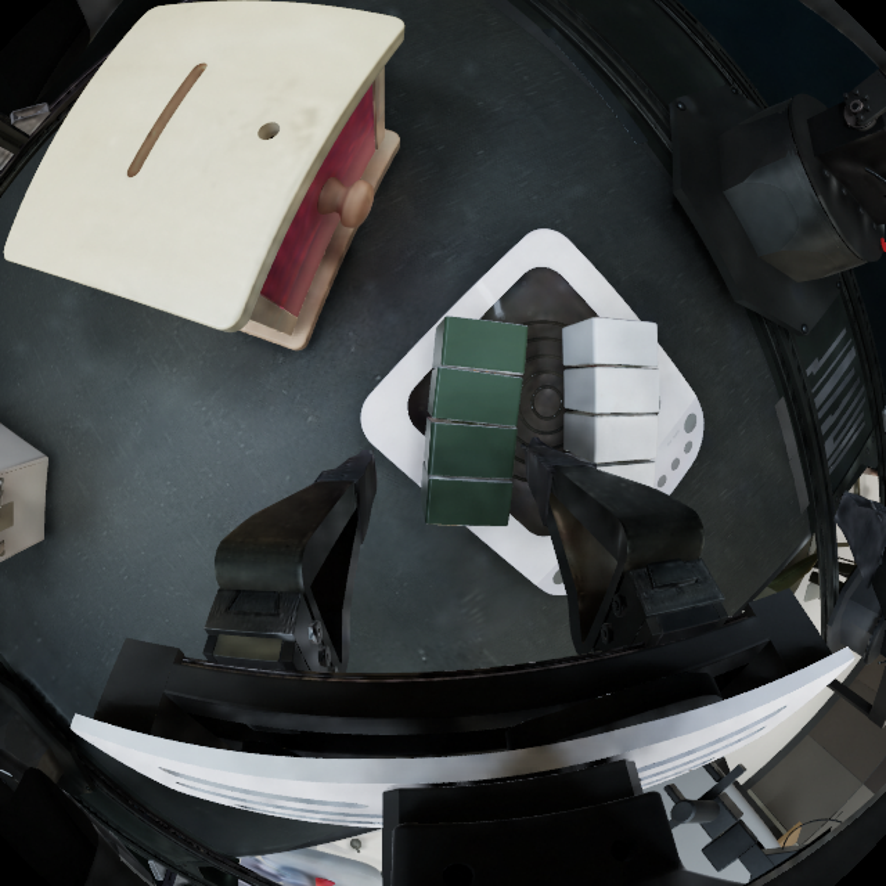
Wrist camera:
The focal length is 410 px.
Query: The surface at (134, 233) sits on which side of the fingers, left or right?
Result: Left.
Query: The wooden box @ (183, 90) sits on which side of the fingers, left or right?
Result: Left.
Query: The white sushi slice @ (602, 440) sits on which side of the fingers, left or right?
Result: Right.
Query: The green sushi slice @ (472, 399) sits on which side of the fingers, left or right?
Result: Right.
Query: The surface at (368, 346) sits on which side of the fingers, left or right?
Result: Left.
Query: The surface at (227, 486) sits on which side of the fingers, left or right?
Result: Left.
